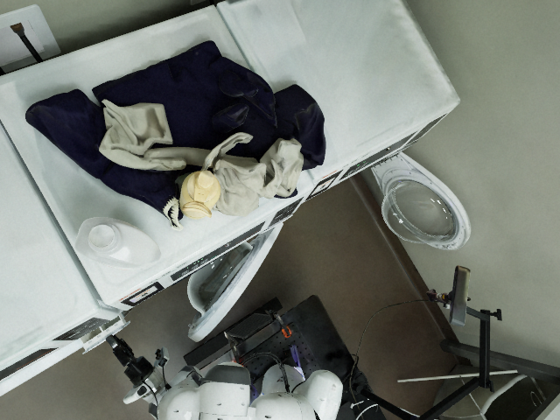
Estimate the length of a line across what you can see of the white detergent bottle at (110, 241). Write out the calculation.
True size ≈ 17.8 cm
Edges: (78, 231), (159, 258)
Apparent size = √((159 − 78)² + (258 − 231)²) = 85 px
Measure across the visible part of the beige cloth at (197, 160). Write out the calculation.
True size ≈ 50.7 cm
Edges: (104, 136), (295, 186)
Apparent size = √((295 − 104)² + (186 − 136)²) = 197 px
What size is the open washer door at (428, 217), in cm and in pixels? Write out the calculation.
True size ≈ 59.2 cm
Edges: (376, 165), (459, 248)
Apparent size = √((459 − 376)² + (248 − 165)²) = 117 px
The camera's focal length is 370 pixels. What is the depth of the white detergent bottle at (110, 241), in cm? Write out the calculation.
Depth = focal length × true size ÷ apparent size = 370 × 17.8 ÷ 85 = 77.5 cm
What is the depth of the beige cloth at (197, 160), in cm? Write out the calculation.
Depth = focal length × true size ÷ apparent size = 370 × 50.7 ÷ 197 = 95.2 cm
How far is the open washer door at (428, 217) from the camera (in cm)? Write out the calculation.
Depth = focal length × true size ÷ apparent size = 370 × 59.2 ÷ 117 = 187.2 cm
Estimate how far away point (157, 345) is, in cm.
200.5
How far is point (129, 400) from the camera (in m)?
1.130
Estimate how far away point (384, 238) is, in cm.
250.4
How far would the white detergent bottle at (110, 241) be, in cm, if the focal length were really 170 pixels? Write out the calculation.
Depth = focal length × true size ÷ apparent size = 170 × 17.8 ÷ 85 = 35.6 cm
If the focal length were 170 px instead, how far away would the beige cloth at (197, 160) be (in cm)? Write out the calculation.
Depth = focal length × true size ÷ apparent size = 170 × 50.7 ÷ 197 = 43.8 cm
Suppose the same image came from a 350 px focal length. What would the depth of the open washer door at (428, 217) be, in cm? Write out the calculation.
Depth = focal length × true size ÷ apparent size = 350 × 59.2 ÷ 117 = 177.1 cm
